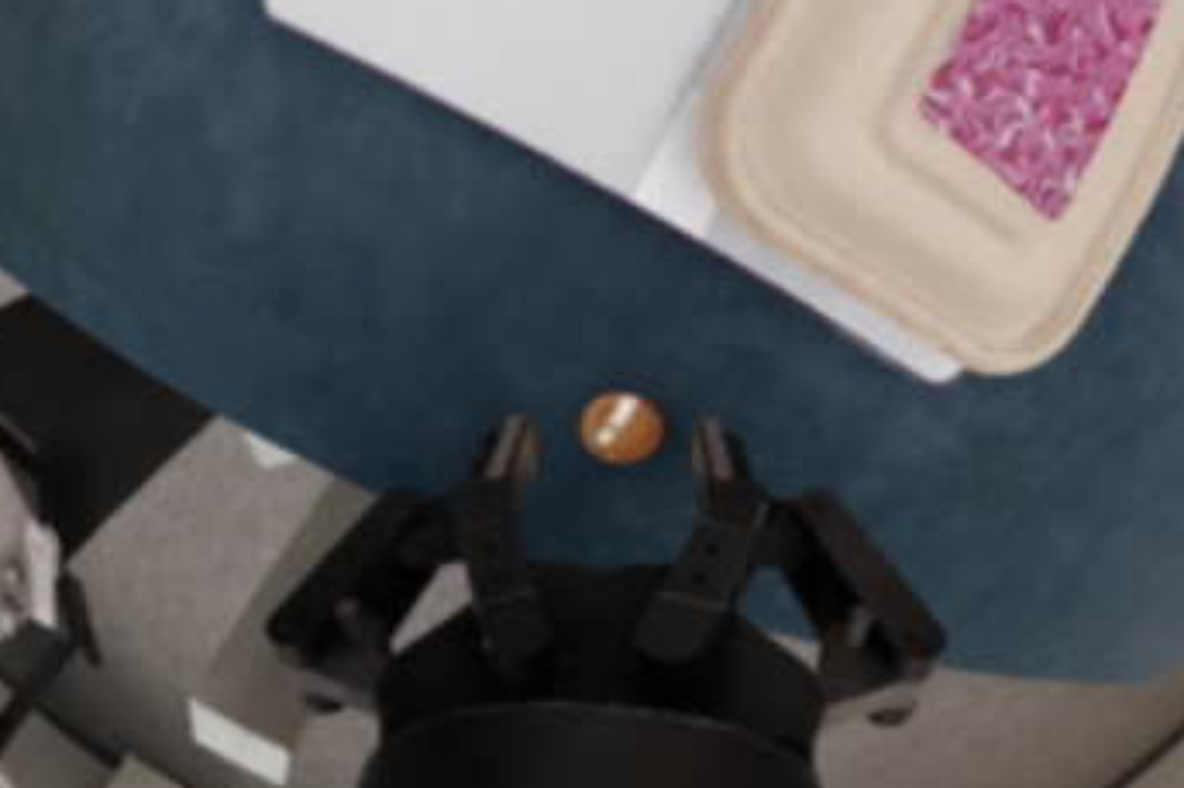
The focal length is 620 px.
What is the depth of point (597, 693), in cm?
9.2
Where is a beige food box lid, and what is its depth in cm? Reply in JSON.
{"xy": [834, 125], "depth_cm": 14.2}
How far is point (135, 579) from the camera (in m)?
1.27
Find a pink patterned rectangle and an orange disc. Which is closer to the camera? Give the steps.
Pink patterned rectangle: at (1003, 80), depth ≈ 13.5 cm
Orange disc: at (628, 435), depth ≈ 21.9 cm
Depths: 13.5 < 21.9
Answer: pink patterned rectangle
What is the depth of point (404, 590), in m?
0.14
